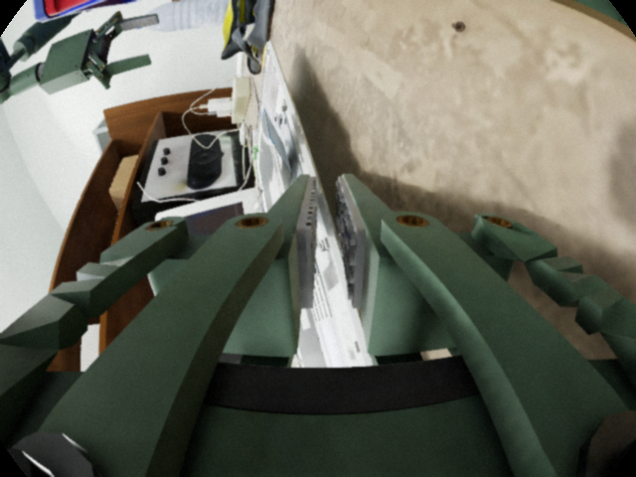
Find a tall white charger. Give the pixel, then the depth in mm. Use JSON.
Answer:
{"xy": [222, 102], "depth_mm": 575}

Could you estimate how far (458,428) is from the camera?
14 mm

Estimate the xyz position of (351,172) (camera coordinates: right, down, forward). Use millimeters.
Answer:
(19, -39, 148)

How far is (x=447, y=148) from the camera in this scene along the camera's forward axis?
0.254 feet

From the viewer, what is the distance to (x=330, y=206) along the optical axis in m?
0.186

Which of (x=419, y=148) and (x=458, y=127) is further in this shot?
(x=419, y=148)

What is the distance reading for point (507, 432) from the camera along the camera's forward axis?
1.1 centimetres

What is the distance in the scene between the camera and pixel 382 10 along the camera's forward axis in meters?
0.085

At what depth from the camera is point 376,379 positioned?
0.021m

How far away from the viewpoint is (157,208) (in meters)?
0.496

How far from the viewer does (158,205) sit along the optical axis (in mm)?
491

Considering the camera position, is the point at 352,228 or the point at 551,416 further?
the point at 352,228

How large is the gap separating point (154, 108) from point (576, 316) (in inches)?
49.34

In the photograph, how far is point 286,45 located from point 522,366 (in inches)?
12.07

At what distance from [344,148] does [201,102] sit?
108.0 centimetres

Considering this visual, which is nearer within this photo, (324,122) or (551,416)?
(551,416)

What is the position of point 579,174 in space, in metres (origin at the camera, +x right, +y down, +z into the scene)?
(0.061, -0.015, 0.037)

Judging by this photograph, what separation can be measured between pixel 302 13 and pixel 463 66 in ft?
0.624
